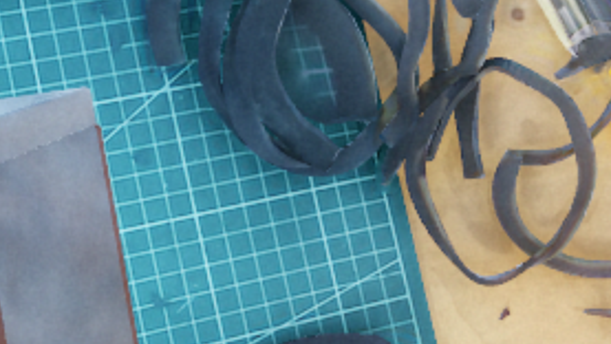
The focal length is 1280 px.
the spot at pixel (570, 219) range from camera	531 mm.
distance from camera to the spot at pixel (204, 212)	503 mm.
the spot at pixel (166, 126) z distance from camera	501 mm.
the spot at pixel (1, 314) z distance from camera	164 mm.
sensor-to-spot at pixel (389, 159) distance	524 mm.
